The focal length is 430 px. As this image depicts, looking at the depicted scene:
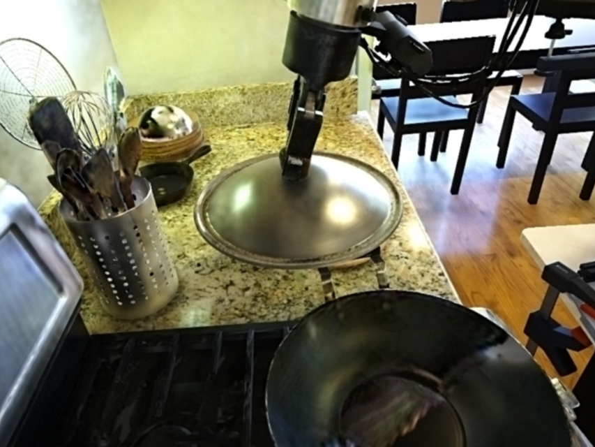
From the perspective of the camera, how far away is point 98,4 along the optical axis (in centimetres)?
101.3

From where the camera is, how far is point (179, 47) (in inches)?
42.94

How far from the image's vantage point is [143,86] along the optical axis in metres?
1.146

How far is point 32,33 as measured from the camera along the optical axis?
2.392 ft

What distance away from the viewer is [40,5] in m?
0.760

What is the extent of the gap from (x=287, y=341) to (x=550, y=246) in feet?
2.092

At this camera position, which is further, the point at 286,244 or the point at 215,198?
the point at 215,198

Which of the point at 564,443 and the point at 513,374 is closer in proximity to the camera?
the point at 564,443

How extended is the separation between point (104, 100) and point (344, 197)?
37.3 cm

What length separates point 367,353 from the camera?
505 millimetres

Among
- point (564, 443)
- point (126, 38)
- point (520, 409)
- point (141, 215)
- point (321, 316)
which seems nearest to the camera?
point (564, 443)

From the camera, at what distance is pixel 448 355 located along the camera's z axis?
19.27 inches

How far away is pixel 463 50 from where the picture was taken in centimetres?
204.7

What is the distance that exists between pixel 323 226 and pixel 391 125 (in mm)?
2007

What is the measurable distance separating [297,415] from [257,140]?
797mm

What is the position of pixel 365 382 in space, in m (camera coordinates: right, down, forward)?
(0.076, 0.177, 0.481)

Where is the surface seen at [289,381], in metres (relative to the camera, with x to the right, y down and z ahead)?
(-0.009, 0.166, 0.450)
